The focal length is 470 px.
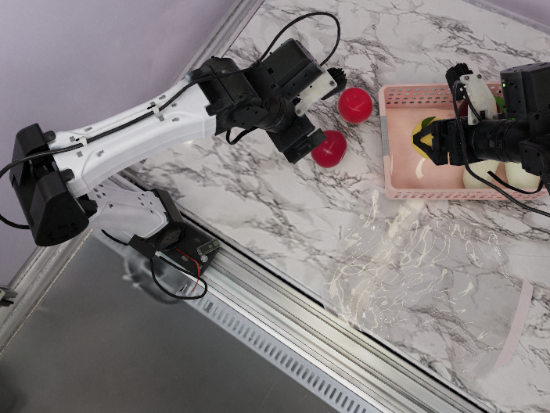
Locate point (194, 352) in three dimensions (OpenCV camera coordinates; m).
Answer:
(-0.146, 0.258, 0.856)

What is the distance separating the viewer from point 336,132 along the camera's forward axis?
0.876m

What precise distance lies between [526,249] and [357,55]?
489 millimetres

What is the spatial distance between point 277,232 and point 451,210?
0.325 meters

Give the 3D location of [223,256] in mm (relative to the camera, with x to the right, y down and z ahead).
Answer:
(-100, 92, 893)

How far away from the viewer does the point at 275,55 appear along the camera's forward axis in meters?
0.570

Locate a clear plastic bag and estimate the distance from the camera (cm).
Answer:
(403, 288), 85.5 cm

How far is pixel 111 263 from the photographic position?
90.3 centimetres

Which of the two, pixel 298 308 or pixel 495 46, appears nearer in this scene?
pixel 298 308

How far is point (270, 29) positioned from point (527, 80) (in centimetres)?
59.8

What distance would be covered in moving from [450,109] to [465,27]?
0.652ft

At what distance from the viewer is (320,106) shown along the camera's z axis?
3.139 ft

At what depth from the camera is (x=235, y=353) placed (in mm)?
852

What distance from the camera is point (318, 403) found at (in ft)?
2.712

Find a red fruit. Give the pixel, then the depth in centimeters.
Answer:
(354,102), 88.9 centimeters

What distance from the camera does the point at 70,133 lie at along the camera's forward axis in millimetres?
486

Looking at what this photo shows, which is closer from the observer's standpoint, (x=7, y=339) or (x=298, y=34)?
(x=7, y=339)

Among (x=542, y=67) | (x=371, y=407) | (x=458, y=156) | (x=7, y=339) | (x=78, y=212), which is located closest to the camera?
(x=78, y=212)

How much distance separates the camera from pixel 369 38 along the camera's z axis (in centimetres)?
99.0
